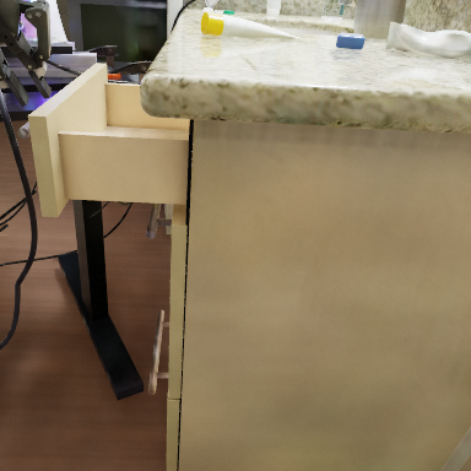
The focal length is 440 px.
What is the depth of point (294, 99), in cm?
38.8
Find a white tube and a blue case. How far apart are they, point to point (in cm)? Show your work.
White tube: at (243, 27), depth ≈ 69.3 cm
Blue case: at (350, 39), depth ≈ 64.5 cm
Difference in the image plane ≈ 15.7 cm
Depth difference = 69.3 − 64.5 = 4.8 cm
Distance = √(difference in the image plane² + depth difference²) = √(15.7² + 4.8²) = 16.4 cm
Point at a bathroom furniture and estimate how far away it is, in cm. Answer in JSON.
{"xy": [172, 418], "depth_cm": 64.4}
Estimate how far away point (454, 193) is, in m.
0.47
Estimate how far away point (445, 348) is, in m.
0.58
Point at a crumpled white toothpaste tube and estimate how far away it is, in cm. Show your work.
Location: (463, 42)
Opposite edges: (444, 57), (447, 30)
Size in pixels = √((447 − 444)² + (57 − 30)²) = 27 px
Physical size ≈ 3.6 cm
Depth = focal length × physical size ÷ size in pixels = 440 × 3.6 ÷ 27 = 58.7 cm
